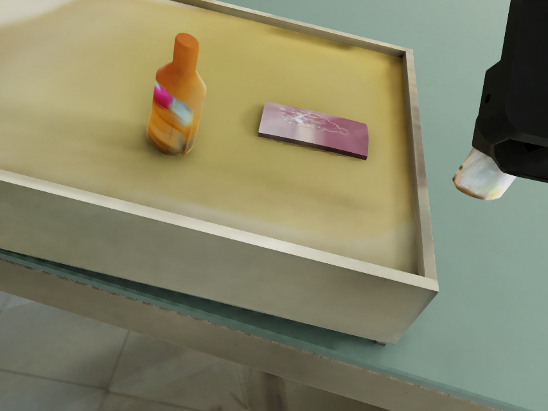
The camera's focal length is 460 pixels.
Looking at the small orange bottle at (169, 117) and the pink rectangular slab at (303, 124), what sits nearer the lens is the small orange bottle.
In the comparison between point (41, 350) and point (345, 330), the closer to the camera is point (345, 330).
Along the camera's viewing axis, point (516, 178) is 38.8 cm out.
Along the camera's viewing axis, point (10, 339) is 102.3 cm out.
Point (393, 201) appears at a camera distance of 24.7 cm.
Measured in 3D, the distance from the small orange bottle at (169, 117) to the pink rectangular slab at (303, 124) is 8.3 cm.
